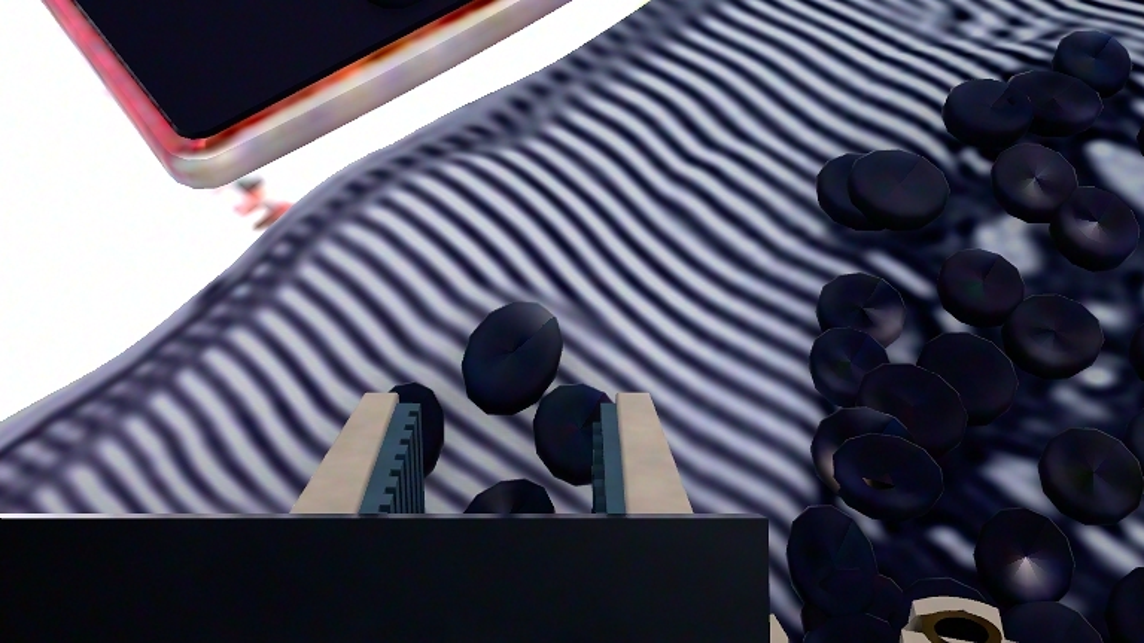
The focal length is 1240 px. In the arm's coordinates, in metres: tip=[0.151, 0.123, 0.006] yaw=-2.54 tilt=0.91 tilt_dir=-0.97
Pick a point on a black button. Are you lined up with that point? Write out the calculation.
Black button: at (1104, 471)
Going straight down, the gripper lands at: (511, 524)
Error right in the picture ≈ 0.082 m
Error up in the picture ≈ 0.007 m
Picture right, in the arm's axes = (cos(yaw), sin(yaw)) = (cos(-2.54), sin(-2.54)) = (-0.824, -0.566)
Picture up, in the arm's axes = (-sin(yaw), cos(yaw)) = (0.566, -0.824)
Move = error right × picture right + error up × picture up = 0.082 × (-0.824, -0.566) + 0.007 × (0.566, -0.824) = (-0.064, -0.052) m
Goal = tip + move = (0.151, 0.123) + (-0.064, -0.052) = (0.087, 0.071) m
Distance to move = √((-0.064)² + (-0.052)²) = 0.082 m
Lined up (within 0.02 m)? 0.082 ≥ 0.02, so no
